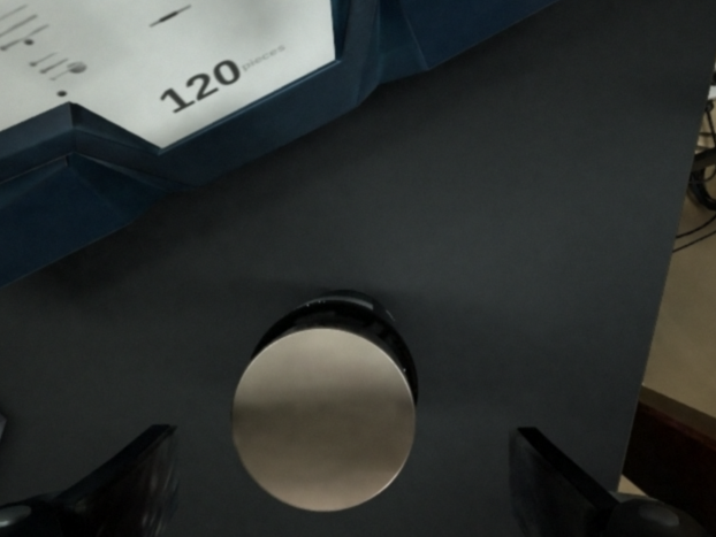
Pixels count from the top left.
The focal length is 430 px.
(1) Depth estimate for the spot at pixel column 55, row 415, please. Reply in plain English.
Solution: Close to 9.7 in.
(2) How far is the spot at pixel column 202, row 151 from me, looking through this camera? Reply in plain English.
Solution: The spot at pixel column 202, row 151 sits about 6.0 in away.
(3) what is distance of the spot at pixel column 665, row 38 to the camera
Reply in plain English.
Solution: The camera is 9.3 in from the spot at pixel column 665, row 38.
(4) How much distance separates the camera from the spot at pixel column 5, row 217? Reply in plain English.
Solution: 5.4 in or so.
(5) What's the depth of the spot at pixel column 225, row 232 in this frame? Reply in plain English.
Solution: 9.6 in or so.
